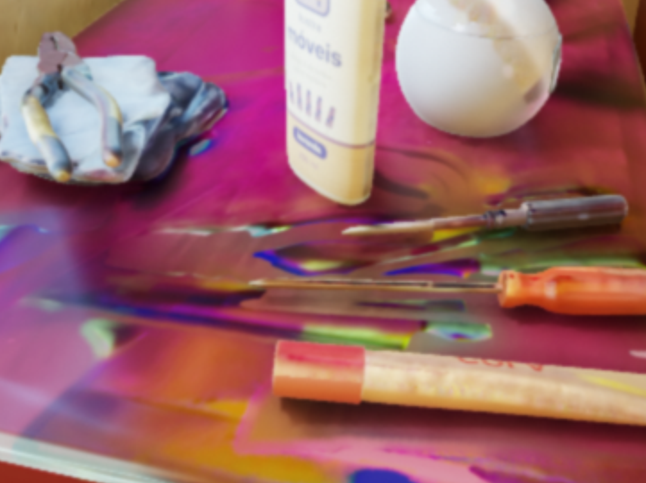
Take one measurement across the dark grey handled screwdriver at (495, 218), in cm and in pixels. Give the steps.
Actual span ≈ 15.3 cm
Edges: (343, 231), (627, 208)
Span in the image = √((627 - 343)² + (231 - 208)²) = 285 px
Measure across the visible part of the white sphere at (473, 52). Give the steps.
Actual span ≈ 9.9 cm
Edges: (399, 37), (557, 69)
Span in the image = √((557 - 399)² + (69 - 37)²) = 161 px
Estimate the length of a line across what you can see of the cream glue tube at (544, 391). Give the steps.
Actual span ≈ 2.1 cm
Edges: (543, 416), (547, 365)
Span in the image = √((547 - 543)² + (416 - 365)²) = 51 px
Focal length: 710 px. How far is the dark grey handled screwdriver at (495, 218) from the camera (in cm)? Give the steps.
Depth = focal length × actual span / span in the image = 710 × 15.3 / 285 = 38.1 cm
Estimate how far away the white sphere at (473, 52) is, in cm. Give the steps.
Depth = focal length × actual span / span in the image = 710 × 9.9 / 161 = 43.7 cm
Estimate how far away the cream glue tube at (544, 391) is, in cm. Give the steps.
Depth = focal length × actual span / span in the image = 710 × 2.1 / 51 = 29.2 cm
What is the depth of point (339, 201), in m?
0.385
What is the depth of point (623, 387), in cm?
28.1
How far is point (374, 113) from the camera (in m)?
0.353
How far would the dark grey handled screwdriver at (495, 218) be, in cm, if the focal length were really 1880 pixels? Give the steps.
Depth = focal length × actual span / span in the image = 1880 × 15.3 / 285 = 100.9 cm
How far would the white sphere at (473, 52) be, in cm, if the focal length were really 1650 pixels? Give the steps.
Depth = focal length × actual span / span in the image = 1650 × 9.9 / 161 = 101.5 cm
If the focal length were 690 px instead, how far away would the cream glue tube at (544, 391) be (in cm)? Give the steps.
Depth = focal length × actual span / span in the image = 690 × 2.1 / 51 = 28.4 cm
